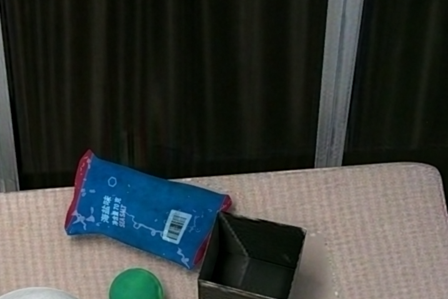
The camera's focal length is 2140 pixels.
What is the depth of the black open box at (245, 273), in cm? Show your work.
Real size ≈ 11.4 cm
Endpoints: (201, 264), (296, 284)
Apparent size = √((296 − 201)² + (284 − 264)²) = 97 px
Distance = focal length × real size / apparent size = 2140 × 11.4 / 97 = 251.5 cm
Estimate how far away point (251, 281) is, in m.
2.61
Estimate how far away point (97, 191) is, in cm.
264.1
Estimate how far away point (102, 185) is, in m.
2.65
